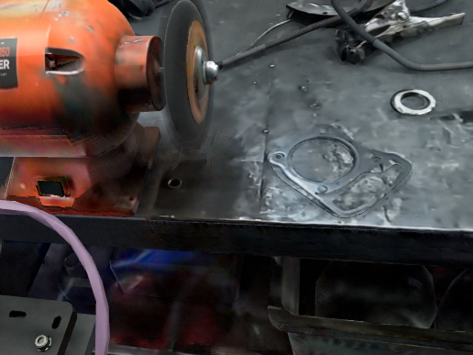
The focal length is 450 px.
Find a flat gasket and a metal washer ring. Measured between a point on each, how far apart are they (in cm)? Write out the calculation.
Flat gasket: at (365, 160), depth ≈ 42.9 cm
Metal washer ring: at (395, 106), depth ≈ 46.8 cm
Offset across the image ≈ 7.5 cm
Depth offset = 46.8 - 42.9 = 3.9 cm
Total distance = √(offset across the image² + depth offset²) = √(7.5² + 3.9²) = 8.5 cm
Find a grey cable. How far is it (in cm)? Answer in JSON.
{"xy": [465, 66], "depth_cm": 49.0}
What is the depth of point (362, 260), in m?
0.419
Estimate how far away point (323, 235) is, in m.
0.401
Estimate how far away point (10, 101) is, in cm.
34.0
